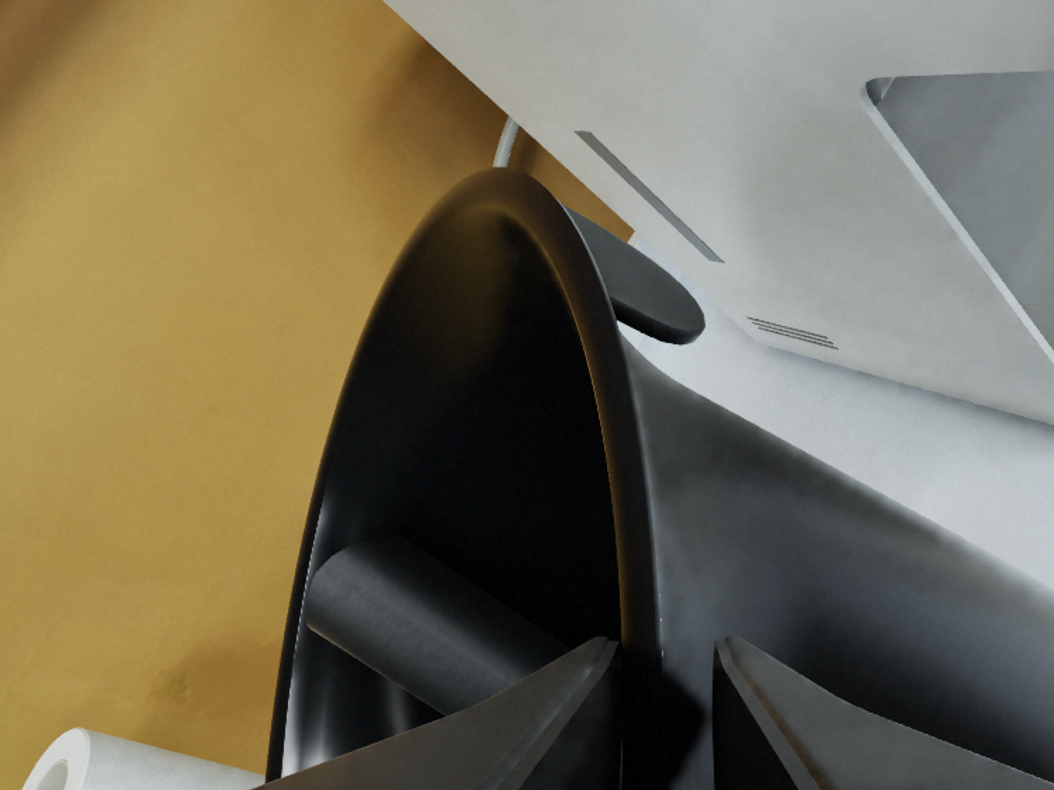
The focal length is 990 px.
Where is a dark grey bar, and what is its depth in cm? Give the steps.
Location: (443, 668)
Endpoints: (395, 682), (465, 579)
Size in the image = √((465 - 395)² + (682 - 579)²) = 125 px
Real size ≈ 2.6 cm
Distance from the camera = focal length × real size / size in the image = 990 × 2.6 / 125 = 20.6 cm
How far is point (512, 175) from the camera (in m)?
0.141
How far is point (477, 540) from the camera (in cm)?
23.2
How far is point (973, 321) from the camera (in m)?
0.422
